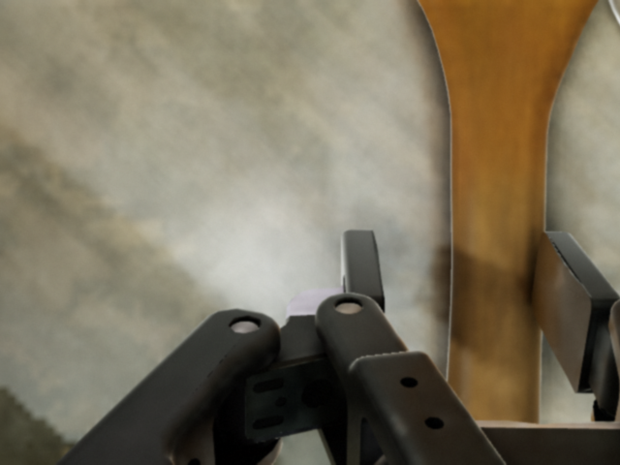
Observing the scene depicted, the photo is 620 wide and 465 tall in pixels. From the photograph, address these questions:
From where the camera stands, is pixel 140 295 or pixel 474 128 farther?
pixel 140 295

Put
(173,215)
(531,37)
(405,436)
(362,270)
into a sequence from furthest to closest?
(173,215), (531,37), (362,270), (405,436)

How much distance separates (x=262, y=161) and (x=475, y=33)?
0.205 ft

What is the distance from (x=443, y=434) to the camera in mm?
87

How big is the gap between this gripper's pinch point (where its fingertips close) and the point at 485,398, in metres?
0.037

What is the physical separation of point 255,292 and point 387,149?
52 mm

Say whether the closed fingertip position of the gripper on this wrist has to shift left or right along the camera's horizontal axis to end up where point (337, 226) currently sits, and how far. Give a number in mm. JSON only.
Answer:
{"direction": "left", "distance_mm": 28}

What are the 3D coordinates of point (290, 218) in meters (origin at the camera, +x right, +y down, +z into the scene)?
(-0.005, -0.004, 0.187)

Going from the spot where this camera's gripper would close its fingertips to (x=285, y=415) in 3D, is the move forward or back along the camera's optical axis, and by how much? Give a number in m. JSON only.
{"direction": "back", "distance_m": 0.051}

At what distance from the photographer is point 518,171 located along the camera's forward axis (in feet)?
0.560

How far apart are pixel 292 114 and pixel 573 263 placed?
0.080 meters

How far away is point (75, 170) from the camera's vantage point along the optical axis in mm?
188

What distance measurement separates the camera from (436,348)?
0.622ft

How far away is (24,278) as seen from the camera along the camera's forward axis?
192mm

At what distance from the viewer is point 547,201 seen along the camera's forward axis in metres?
0.184

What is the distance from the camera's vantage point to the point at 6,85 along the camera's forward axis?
0.186 meters

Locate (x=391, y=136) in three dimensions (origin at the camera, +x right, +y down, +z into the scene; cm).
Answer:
(2.1, -2.5, 18.3)

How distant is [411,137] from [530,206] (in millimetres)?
35

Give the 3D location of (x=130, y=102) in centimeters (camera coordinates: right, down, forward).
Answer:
(-4.7, -3.4, 18.5)

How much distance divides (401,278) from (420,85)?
51 mm

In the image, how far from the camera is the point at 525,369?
17.8 centimetres

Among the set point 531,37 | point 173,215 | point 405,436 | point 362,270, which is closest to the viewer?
point 405,436

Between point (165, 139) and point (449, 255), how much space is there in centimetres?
8.1

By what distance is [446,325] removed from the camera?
0.189 meters

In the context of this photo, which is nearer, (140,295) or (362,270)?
(362,270)

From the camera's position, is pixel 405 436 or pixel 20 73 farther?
pixel 20 73

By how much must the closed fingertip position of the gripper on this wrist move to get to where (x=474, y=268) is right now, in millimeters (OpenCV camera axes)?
(6, 1, 2)
